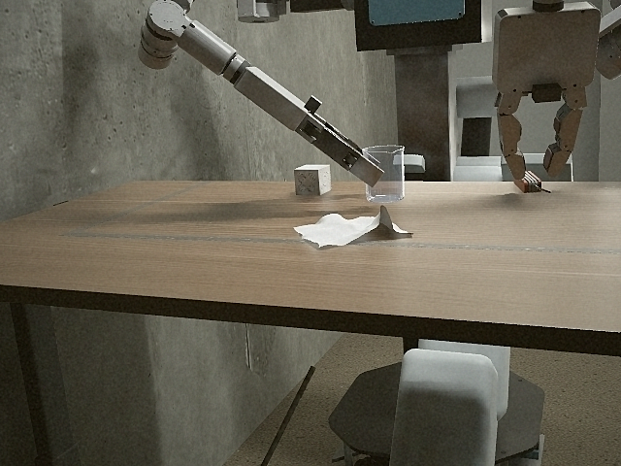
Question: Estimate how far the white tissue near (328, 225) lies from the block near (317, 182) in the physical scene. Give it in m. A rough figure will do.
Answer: Roughly 0.3 m.

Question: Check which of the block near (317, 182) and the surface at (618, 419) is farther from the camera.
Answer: The surface at (618, 419) is the farther one.

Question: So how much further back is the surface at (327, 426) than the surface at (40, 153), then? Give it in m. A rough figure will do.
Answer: Estimated 0.9 m.

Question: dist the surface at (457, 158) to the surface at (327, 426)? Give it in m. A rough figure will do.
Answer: That's roughly 1.1 m.

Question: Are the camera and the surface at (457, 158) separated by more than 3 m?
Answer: No.

